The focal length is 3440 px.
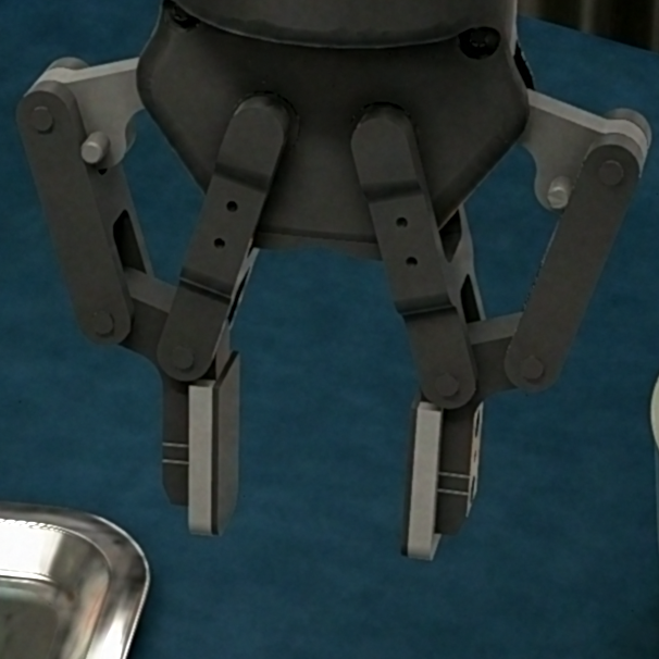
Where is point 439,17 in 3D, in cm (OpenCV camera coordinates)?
(2.2, -6.3, 69.5)

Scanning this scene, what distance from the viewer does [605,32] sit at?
4.957 ft

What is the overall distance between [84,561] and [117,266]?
9.62 inches

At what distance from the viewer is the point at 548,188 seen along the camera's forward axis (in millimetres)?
728

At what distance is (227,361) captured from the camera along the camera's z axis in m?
0.767

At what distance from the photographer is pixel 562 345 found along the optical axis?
2.404ft

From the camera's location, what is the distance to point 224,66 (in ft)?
2.377

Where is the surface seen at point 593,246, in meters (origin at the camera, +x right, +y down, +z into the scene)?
(0.055, -0.017, 0.723)

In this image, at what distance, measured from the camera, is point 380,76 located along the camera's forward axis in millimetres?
719

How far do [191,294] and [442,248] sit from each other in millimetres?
56

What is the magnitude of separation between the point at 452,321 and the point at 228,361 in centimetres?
5.9

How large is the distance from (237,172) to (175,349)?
47 millimetres

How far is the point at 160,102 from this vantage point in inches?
28.75

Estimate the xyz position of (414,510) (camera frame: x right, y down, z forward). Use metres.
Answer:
(0.019, 0.040, 0.755)

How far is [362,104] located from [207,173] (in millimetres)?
38

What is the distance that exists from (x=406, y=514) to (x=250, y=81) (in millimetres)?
103

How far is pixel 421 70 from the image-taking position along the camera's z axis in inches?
28.22

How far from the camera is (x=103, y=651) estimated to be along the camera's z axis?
0.936 meters
